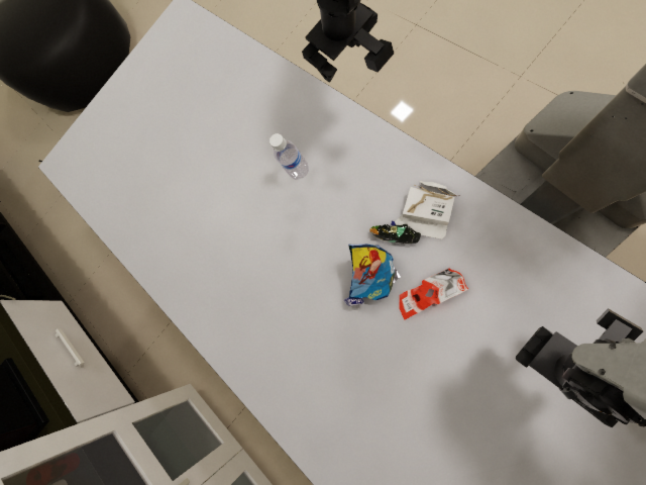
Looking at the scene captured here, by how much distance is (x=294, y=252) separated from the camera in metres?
0.823

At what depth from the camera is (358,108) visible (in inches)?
33.67

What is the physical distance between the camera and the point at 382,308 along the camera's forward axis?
2.444 feet

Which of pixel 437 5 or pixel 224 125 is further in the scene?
pixel 437 5

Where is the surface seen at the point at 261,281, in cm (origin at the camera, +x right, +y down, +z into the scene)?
(-15.6, 9.9, 82.9)

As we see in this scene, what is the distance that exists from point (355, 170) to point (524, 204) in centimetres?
72.1

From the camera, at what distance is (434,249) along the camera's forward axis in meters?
0.742

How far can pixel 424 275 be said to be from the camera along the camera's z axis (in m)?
0.736

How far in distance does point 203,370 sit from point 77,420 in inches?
23.95

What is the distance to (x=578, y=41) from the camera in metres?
1.491

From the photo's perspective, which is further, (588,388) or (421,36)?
(421,36)

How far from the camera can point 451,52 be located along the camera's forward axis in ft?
5.354

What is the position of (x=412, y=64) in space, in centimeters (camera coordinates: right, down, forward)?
(46.1, -91.9, 167.2)

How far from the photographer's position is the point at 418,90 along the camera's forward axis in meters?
1.637

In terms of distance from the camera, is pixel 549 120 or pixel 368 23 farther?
pixel 549 120

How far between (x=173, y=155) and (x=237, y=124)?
0.727ft

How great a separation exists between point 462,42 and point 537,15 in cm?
35.0
